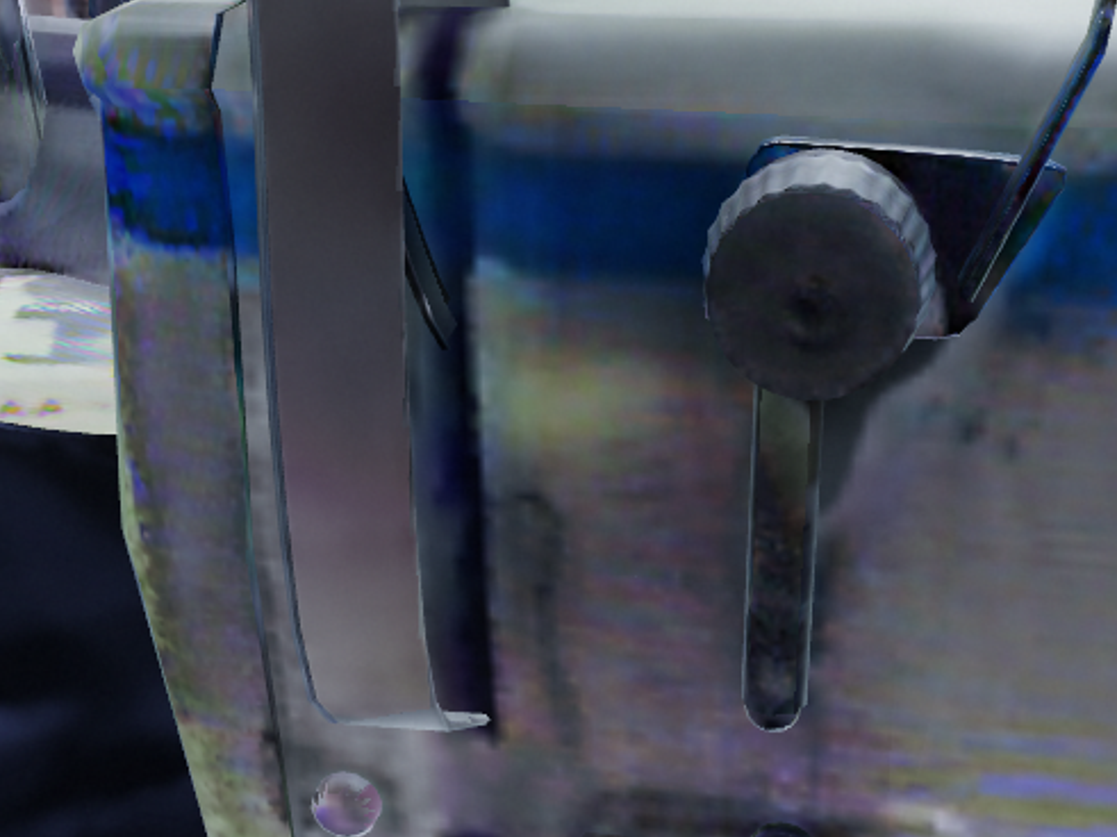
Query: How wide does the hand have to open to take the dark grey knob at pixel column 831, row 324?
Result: Just about 1.7 cm.
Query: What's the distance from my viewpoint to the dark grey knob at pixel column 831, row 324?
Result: The depth is 12.3 cm.
